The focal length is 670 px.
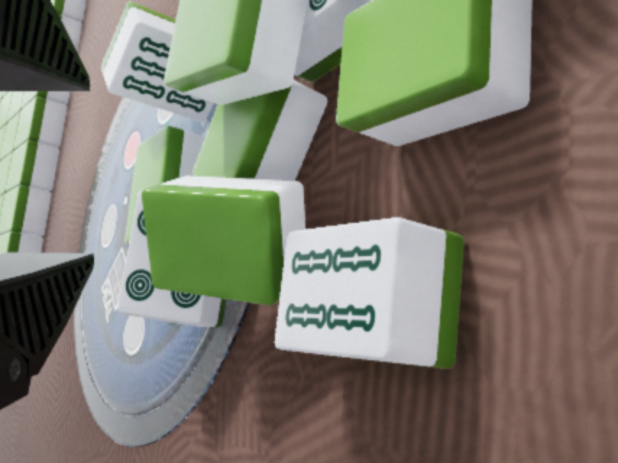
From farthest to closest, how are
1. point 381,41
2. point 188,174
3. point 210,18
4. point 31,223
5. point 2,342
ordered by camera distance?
point 31,223, point 188,174, point 210,18, point 381,41, point 2,342

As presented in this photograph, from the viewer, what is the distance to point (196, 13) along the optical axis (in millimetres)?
231

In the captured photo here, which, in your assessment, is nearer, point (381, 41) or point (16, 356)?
point (16, 356)

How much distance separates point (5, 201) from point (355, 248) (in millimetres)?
457

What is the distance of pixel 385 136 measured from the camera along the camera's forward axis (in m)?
0.20

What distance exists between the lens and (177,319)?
0.833ft

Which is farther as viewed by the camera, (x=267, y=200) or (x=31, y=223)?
(x=31, y=223)

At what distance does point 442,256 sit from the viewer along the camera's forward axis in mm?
174

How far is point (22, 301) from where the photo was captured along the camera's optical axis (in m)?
0.16

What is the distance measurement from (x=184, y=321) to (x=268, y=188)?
7.0 cm

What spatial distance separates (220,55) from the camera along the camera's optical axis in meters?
0.21

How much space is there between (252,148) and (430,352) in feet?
0.34

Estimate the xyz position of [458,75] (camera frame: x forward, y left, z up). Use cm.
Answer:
(15.9, -3.5, 3.7)

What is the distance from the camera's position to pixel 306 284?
0.628 feet

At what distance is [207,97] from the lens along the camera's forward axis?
0.25 metres

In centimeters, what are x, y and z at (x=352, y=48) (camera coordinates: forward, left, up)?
(19.6, -1.3, 5.3)

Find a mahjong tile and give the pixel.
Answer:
(239, 235)

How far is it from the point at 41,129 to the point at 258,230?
390 millimetres
